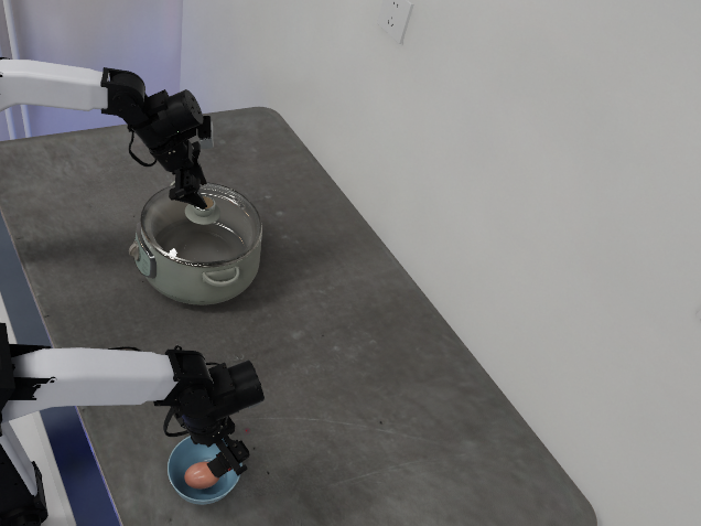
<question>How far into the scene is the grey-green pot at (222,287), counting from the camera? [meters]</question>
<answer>1.28 metres</answer>
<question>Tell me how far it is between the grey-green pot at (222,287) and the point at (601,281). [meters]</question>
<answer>0.71 metres</answer>
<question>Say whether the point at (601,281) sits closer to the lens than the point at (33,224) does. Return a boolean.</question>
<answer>true</answer>
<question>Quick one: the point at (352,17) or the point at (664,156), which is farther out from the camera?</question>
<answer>the point at (352,17)</answer>
